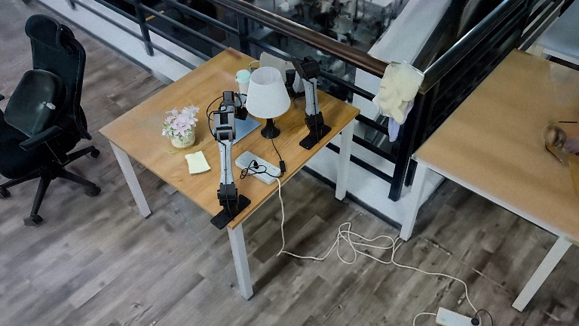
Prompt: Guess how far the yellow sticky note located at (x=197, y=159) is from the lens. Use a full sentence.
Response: The estimated depth of the yellow sticky note located at (x=197, y=159) from the camera is 8 ft.

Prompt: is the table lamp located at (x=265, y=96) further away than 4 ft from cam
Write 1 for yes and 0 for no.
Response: 1

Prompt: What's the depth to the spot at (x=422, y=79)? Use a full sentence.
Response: From the lens, the spot at (x=422, y=79) is about 7 ft away.

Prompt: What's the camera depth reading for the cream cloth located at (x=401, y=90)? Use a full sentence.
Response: The distance from the camera to the cream cloth located at (x=401, y=90) comes out to 8 ft.

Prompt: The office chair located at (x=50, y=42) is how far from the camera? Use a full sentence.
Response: The z-distance from the camera to the office chair located at (x=50, y=42) is 9 ft.

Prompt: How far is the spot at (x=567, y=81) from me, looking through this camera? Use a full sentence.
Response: The camera depth at the spot at (x=567, y=81) is 9 ft.

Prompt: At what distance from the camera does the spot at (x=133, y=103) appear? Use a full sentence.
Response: Seen from the camera, the spot at (x=133, y=103) lies at a depth of 13 ft.

